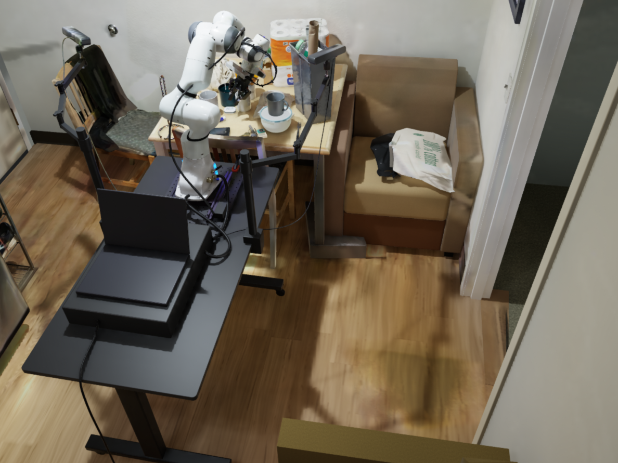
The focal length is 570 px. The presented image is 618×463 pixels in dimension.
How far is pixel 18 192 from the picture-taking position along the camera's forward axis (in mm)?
3774

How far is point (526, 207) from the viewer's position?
361.0 centimetres

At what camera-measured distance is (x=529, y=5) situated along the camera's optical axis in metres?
2.163

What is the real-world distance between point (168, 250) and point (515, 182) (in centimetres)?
150.6

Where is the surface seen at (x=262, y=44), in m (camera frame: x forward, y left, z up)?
(2.705, 0.220, 0.883)

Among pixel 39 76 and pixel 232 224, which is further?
pixel 39 76

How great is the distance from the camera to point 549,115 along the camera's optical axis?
11.252ft

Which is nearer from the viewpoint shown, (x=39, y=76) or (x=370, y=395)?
(x=370, y=395)

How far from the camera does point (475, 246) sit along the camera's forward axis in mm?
2826

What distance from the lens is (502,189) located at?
100.49 inches

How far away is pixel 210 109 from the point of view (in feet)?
7.235

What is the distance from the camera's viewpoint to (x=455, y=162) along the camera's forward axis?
9.636ft

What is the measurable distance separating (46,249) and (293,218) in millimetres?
1470

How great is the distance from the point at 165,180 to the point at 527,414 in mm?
1747

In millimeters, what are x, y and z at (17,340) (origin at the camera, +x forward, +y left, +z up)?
(2906, 1470, -552)

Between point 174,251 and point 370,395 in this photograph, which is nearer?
point 174,251

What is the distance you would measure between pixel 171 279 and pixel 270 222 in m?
1.122
